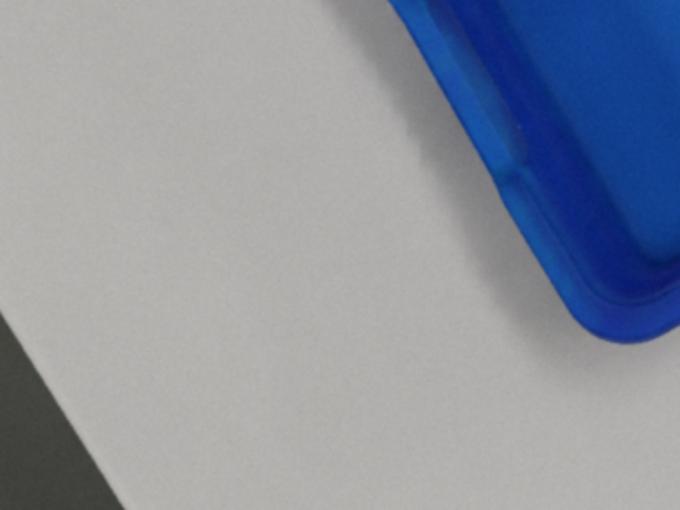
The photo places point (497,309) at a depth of 143 cm.
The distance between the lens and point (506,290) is 143 cm.
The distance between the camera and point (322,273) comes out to 144 cm.
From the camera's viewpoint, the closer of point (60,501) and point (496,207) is point (496,207).
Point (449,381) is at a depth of 143 cm.
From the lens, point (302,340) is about 145 cm away.
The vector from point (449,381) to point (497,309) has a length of 3 cm.
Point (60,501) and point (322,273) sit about 85 cm from each other.
